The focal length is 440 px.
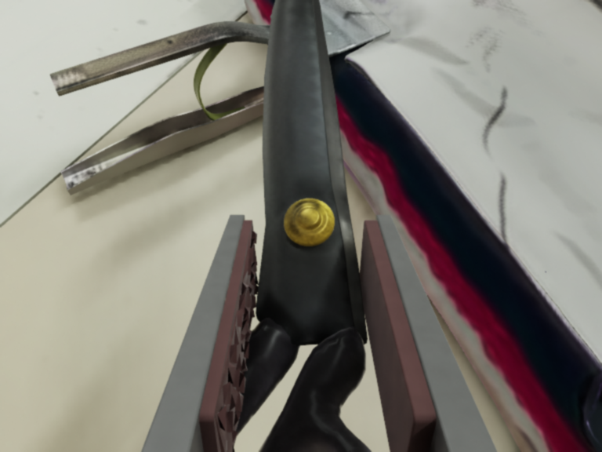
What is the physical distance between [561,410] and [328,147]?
0.457ft

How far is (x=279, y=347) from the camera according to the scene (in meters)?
0.097

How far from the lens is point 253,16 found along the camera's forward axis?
334mm

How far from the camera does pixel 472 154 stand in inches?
7.81

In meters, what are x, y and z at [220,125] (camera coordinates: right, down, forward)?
(-0.051, -0.064, 0.279)

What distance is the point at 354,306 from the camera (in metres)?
0.105

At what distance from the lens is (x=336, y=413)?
9.2cm

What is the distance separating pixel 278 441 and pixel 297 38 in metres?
0.108

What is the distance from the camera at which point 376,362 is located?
8.7cm

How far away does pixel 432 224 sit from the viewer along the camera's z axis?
8.41 inches

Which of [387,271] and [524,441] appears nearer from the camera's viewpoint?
[387,271]

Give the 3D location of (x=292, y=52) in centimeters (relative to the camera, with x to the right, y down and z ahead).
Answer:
(-0.2, -5.1, 12.8)

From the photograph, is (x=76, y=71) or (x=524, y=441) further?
(x=76, y=71)

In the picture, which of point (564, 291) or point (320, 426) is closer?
point (320, 426)

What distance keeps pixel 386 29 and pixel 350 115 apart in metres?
0.062

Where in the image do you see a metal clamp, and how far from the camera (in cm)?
[145,149], 26.1 cm

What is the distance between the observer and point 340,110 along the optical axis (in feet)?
0.856

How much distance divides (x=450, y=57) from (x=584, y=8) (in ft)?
0.278
